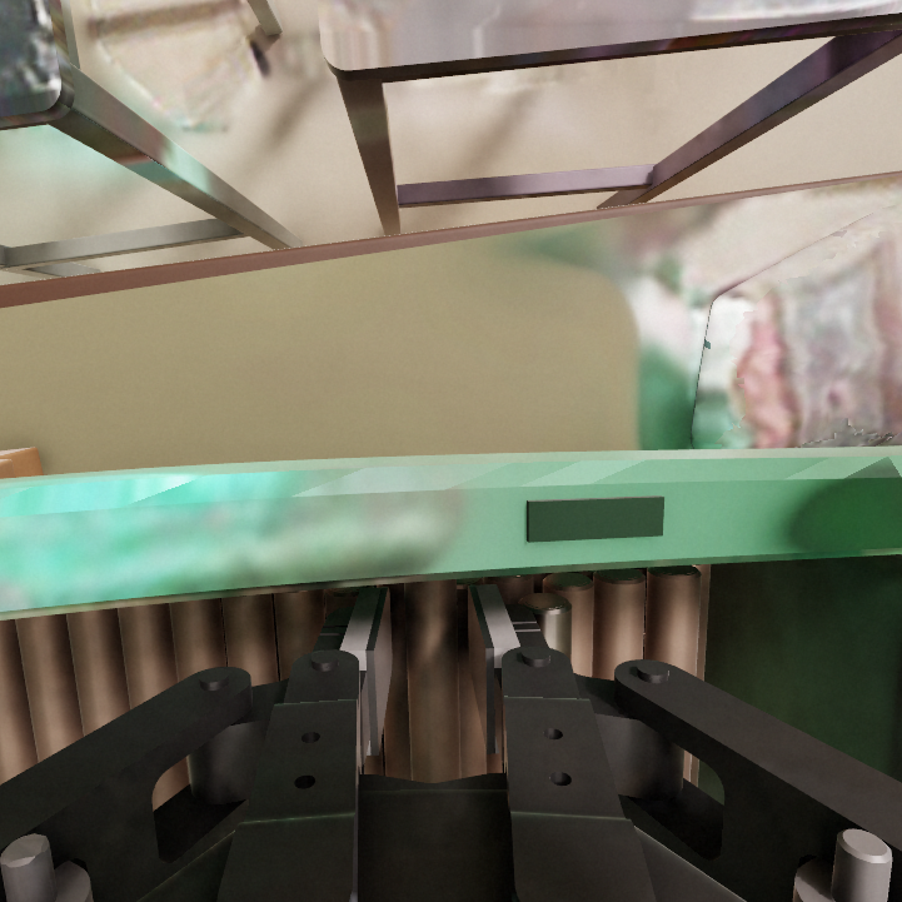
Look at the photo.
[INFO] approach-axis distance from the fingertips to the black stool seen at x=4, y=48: 183 mm.
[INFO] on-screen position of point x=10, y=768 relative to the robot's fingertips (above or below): Below.
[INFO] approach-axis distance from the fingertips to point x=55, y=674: 8 mm.
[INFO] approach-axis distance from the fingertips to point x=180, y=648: 7 mm.
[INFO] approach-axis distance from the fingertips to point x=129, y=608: 6 mm.
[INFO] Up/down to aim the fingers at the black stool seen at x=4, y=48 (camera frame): Up.
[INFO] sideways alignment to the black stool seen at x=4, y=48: Left 196 mm.
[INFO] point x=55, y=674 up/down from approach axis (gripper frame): Down 16 mm.
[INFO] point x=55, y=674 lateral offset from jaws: Left 96 mm.
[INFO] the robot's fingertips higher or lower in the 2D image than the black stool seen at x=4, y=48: Lower.
